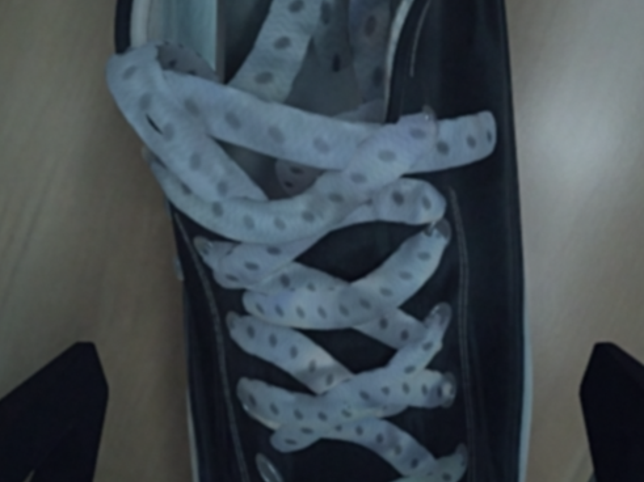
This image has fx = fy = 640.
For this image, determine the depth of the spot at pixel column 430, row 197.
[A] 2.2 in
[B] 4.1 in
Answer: [B]
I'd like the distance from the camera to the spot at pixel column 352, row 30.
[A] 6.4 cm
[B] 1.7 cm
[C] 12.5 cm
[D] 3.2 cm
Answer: [C]
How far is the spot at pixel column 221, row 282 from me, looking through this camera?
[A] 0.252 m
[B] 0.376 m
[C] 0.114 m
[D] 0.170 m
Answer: [C]
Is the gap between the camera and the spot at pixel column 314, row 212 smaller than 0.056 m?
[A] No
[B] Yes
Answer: [A]
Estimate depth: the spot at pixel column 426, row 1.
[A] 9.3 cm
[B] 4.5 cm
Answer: [A]
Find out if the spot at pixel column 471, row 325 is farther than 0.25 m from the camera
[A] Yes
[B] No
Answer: [B]
